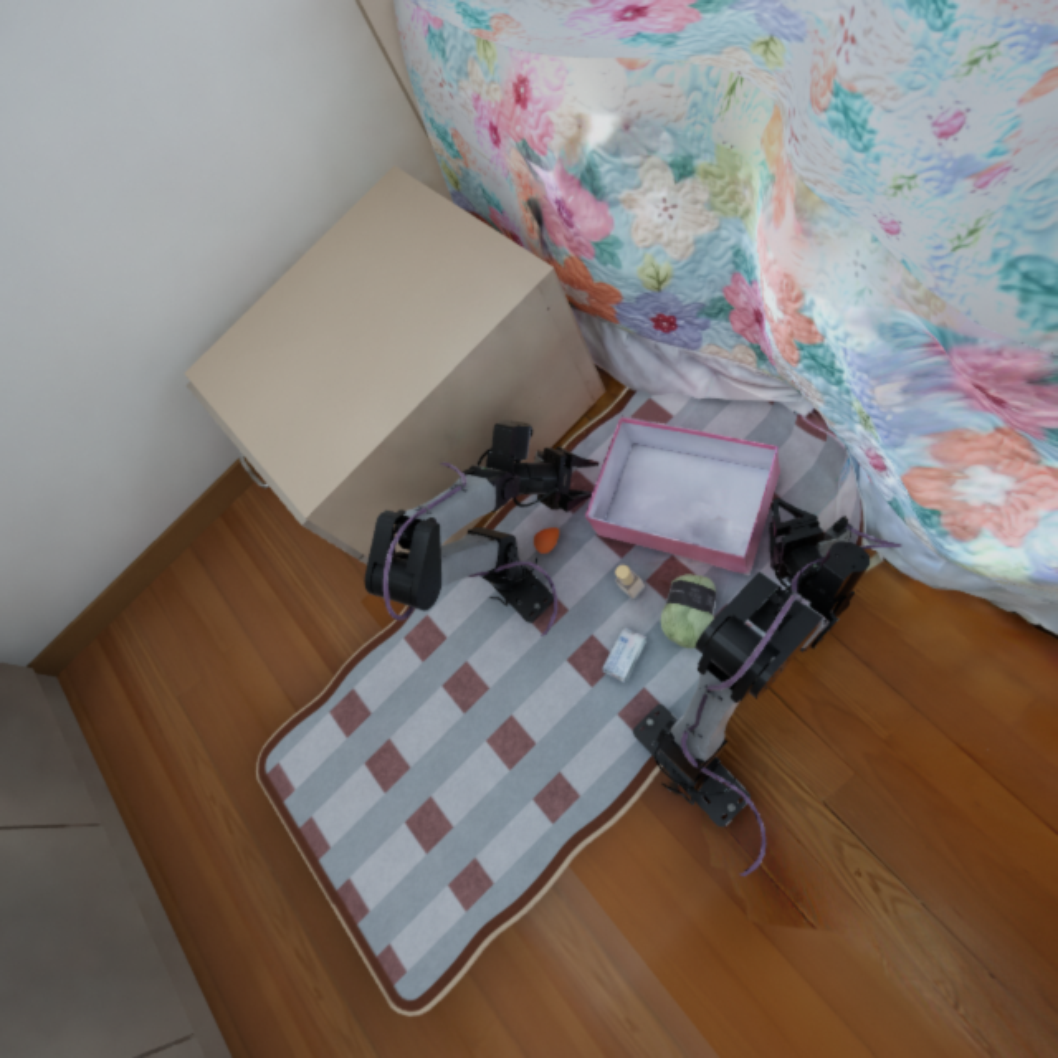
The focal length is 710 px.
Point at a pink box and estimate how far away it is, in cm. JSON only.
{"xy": [667, 495], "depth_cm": 134.3}
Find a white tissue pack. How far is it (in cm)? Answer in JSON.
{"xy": [627, 647], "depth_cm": 125.1}
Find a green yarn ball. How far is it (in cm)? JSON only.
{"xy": [688, 629], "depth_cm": 118.6}
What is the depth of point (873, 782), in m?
1.091
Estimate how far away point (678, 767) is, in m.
1.074
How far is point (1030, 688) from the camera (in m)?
1.070
